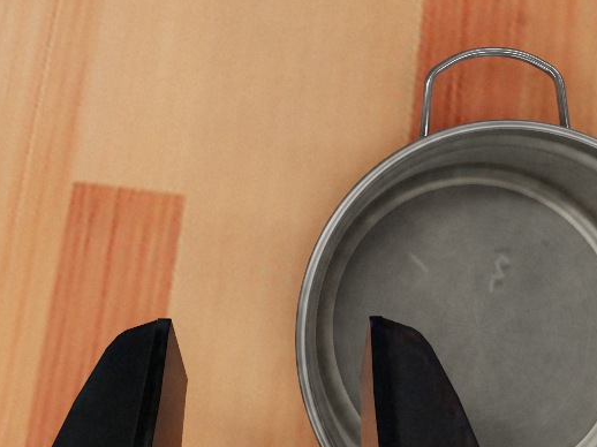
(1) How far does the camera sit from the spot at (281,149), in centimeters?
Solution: Approx. 16.7 centimeters.
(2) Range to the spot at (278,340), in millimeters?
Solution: Approx. 162 millimeters.
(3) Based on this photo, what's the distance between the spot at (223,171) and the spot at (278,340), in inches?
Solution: Approx. 1.9 inches.
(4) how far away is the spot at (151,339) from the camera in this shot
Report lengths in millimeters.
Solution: Approx. 103 millimeters.
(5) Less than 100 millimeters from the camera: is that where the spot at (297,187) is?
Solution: No.
